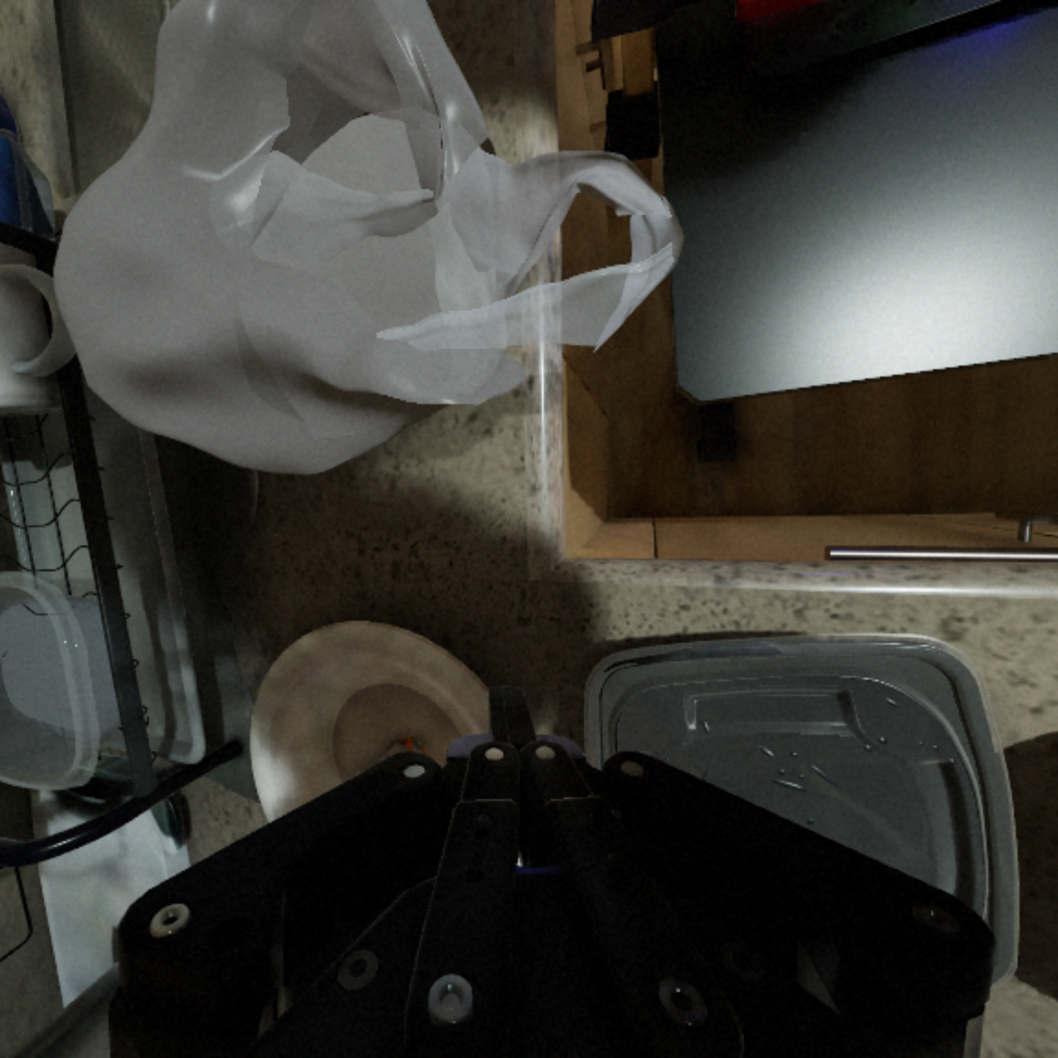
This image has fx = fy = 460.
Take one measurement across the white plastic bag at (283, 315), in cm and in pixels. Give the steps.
Real span ≈ 26.1 cm
Opposite edges: (185, 442), (466, 82)
Apparent span = √((466 - 185)² + (442 - 82)²) = 457 px
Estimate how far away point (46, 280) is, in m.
0.294
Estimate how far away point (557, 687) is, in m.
0.310
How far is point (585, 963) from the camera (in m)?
0.063
